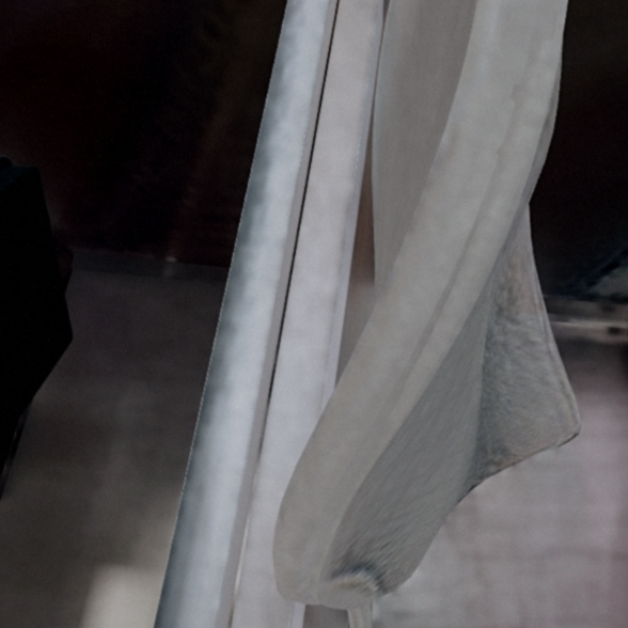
Q: how much to nudge the hand left or right for pixel 265,56
A: Left: 4.8 cm
Q: Figure out whether pixel 584,214 lies left or right of the hand.
A: Right
Q: Along the line the hand is pointing, how far ahead of the fingertips does pixel 265,56 lie?
A: 29.8 cm
Q: Would a 10 cm advance of the TCP along its approach vector fall short of pixel 248,16? Yes or no?
A: Yes
Q: How far ahead along the tool axis is pixel 584,214 from the TCP?
A: 35.6 cm
Q: Relative to the TCP, is pixel 248,16 off to the right? Yes or no?
A: No
